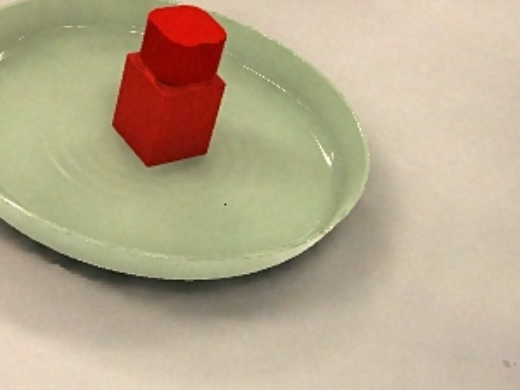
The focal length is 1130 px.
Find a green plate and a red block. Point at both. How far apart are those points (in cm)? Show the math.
Green plate: pixel (11, 106), depth: about 47.0 cm
Red block: pixel (173, 54), depth: about 43.4 cm
Difference across the image: about 7.3 cm
Depth difference = 47.0 - 43.4 = 3.6 cm
Total distance = sqrt(difference across the image^2 + depth difference^2) = sqrt(7.3^2 + 3.6^2) = 8.1 cm
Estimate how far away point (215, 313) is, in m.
0.41
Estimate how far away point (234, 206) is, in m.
0.46
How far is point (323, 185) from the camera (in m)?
0.48
